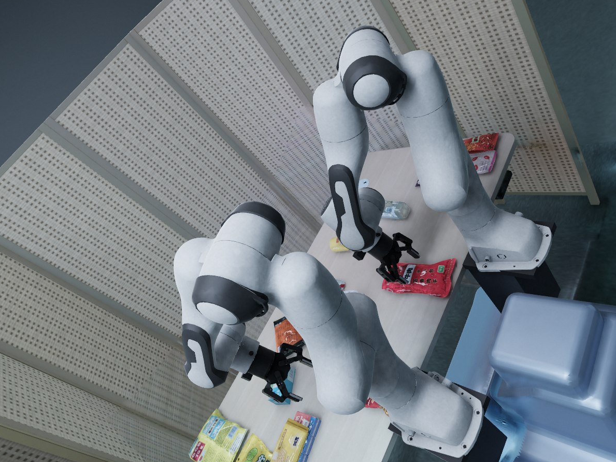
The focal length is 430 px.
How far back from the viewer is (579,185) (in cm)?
191.1

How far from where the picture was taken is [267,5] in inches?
66.31

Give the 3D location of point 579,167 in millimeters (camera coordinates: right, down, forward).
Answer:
(1147, -270, 1822)

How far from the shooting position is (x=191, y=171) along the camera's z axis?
2187mm

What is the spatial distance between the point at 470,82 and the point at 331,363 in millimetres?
1409

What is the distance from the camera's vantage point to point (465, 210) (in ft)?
3.571

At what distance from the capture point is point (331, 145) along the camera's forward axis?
0.969 meters

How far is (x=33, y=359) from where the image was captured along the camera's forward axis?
1.640 metres

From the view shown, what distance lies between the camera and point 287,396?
111.6cm

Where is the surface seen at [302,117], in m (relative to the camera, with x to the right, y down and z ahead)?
(-0.026, -0.532, 2.039)

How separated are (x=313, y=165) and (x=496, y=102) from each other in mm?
913

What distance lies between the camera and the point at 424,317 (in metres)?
1.255

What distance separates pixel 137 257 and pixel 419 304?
1.435 metres

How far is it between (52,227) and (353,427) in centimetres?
153.2

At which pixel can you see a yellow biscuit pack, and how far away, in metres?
(293, 429), 1.241 metres

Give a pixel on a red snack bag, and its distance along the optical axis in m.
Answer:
(480, 146), 1.508 m

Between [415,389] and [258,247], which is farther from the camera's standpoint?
[415,389]

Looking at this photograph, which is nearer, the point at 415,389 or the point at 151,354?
the point at 415,389

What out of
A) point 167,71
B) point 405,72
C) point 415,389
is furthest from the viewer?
point 167,71

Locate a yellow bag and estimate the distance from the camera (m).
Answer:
[218,433], 1.446 m
